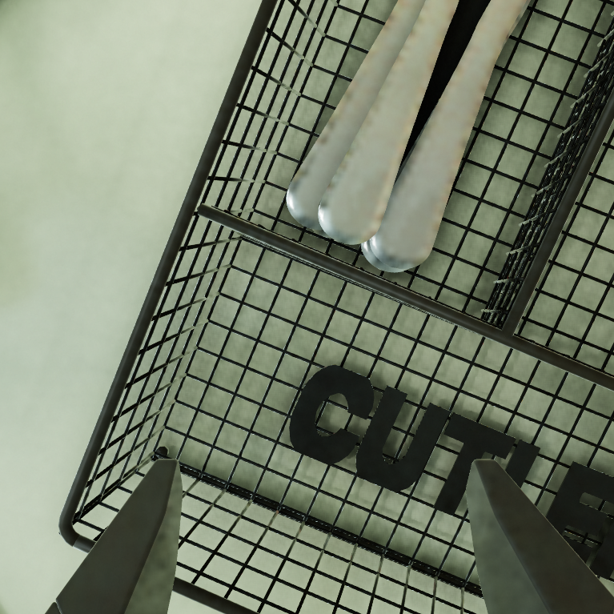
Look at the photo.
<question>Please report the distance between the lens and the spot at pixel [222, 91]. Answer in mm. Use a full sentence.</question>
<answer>From the lens, the spot at pixel [222, 91] is about 217 millimeters away.</answer>
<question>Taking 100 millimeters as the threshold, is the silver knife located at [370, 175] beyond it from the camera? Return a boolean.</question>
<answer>True</answer>
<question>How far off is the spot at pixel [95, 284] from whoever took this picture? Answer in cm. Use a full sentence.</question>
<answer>Along the camera's viewing axis, the spot at pixel [95, 284] is 22.5 centimeters out.</answer>
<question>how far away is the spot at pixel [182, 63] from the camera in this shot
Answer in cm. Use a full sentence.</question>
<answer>The depth of the spot at pixel [182, 63] is 21.7 centimeters.</answer>
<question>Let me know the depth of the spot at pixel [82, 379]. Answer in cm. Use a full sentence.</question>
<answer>Along the camera's viewing axis, the spot at pixel [82, 379] is 22.9 centimeters out.</answer>
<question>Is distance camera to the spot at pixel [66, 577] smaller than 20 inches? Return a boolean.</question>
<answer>True</answer>
